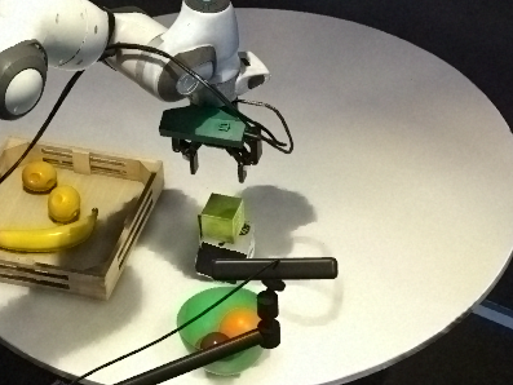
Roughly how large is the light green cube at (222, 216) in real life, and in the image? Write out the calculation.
True size ≈ 7.4 cm
Edges: (218, 240), (227, 195)
Apparent size = √((227 − 218)² + (240 − 195)²) = 46 px
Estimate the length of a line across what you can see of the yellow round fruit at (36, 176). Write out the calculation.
True size ≈ 5.9 cm
Edges: (21, 176), (56, 176)
Apparent size = 56 − 21 = 35 px
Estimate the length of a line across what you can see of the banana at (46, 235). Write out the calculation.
True size ≈ 15.5 cm
Edges: (2, 246), (94, 225)
Apparent size = √((94 − 2)² + (246 − 225)²) = 94 px
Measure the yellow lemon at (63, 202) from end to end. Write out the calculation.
True size ≈ 6.0 cm
Edges: (63, 185), (63, 220)
Apparent size = 220 − 185 = 35 px
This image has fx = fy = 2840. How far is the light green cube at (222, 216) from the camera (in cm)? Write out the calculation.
Distance = focal length × true size / apparent size = 2840 × 7.4 / 46 = 456.9 cm
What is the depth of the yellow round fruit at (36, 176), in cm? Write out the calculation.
Distance = focal length × true size / apparent size = 2840 × 5.9 / 35 = 478.7 cm
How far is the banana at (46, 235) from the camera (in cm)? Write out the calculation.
Distance = focal length × true size / apparent size = 2840 × 15.5 / 94 = 468.3 cm
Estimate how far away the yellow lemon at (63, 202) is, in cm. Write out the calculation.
Distance = focal length × true size / apparent size = 2840 × 6.0 / 35 = 486.9 cm
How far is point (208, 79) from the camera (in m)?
4.26
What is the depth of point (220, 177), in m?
4.79
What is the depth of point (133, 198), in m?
4.76
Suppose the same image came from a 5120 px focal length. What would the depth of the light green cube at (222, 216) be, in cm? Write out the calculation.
Distance = focal length × true size / apparent size = 5120 × 7.4 / 46 = 823.7 cm
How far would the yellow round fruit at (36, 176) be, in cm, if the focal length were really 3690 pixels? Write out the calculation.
Distance = focal length × true size / apparent size = 3690 × 5.9 / 35 = 622.0 cm
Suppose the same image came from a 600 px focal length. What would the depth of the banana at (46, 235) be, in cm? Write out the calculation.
Distance = focal length × true size / apparent size = 600 × 15.5 / 94 = 98.9 cm
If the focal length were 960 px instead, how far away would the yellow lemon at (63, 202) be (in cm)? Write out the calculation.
Distance = focal length × true size / apparent size = 960 × 6.0 / 35 = 164.6 cm
